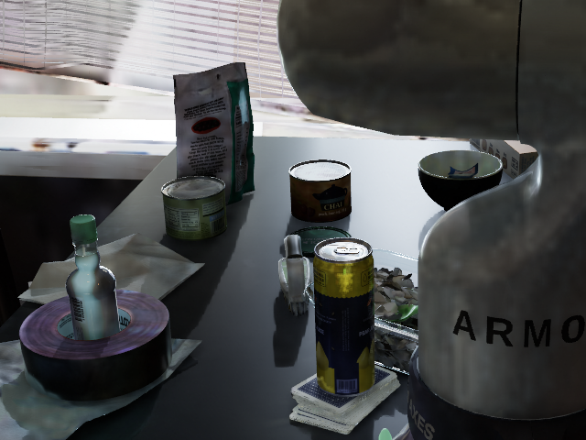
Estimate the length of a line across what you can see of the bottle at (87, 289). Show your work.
Real span ≈ 4.8 cm
Edges: (67, 293), (115, 286)
Apparent span = √((115 − 67)² + (293 − 286)²) = 49 px
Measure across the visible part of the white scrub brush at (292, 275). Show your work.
Real span ≈ 3.8 cm
Edges: (278, 275), (311, 275)
Apparent span = 311 − 278 = 33 px
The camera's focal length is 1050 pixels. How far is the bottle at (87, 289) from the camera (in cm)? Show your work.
Distance = focal length × real span ÷ apparent span = 1050 × 4.8 ÷ 49 = 102.9 cm
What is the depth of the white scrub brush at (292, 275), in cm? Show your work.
Distance = focal length × real span ÷ apparent span = 1050 × 3.8 ÷ 33 = 120.9 cm
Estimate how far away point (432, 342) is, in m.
0.573
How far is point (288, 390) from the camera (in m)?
1.050
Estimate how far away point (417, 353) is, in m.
0.624
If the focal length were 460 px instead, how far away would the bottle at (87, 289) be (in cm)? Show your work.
Distance = focal length × real span ÷ apparent span = 460 × 4.8 ÷ 49 = 45.1 cm
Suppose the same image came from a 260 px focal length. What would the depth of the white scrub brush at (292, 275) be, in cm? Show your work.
Distance = focal length × real span ÷ apparent span = 260 × 3.8 ÷ 33 = 29.9 cm
